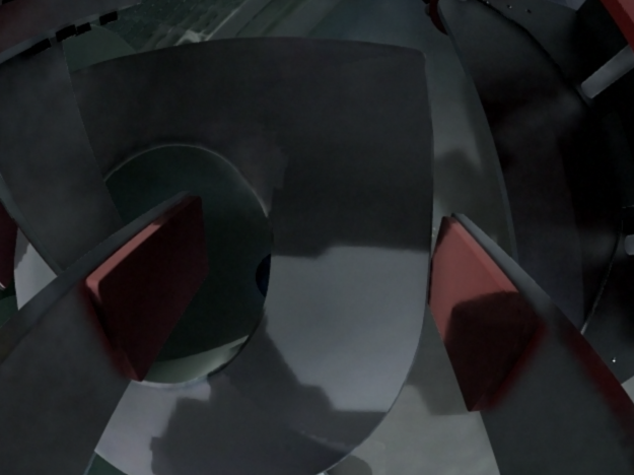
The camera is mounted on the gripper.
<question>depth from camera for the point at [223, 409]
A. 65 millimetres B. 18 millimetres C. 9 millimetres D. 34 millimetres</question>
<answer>A. 65 millimetres</answer>
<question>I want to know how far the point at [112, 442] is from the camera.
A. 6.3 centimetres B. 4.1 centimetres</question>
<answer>A. 6.3 centimetres</answer>
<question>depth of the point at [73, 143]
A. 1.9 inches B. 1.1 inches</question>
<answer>A. 1.9 inches</answer>
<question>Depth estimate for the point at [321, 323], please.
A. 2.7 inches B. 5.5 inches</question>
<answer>A. 2.7 inches</answer>
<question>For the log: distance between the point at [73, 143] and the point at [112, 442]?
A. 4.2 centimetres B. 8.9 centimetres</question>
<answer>B. 8.9 centimetres</answer>
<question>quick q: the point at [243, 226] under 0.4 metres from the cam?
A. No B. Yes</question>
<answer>B. Yes</answer>
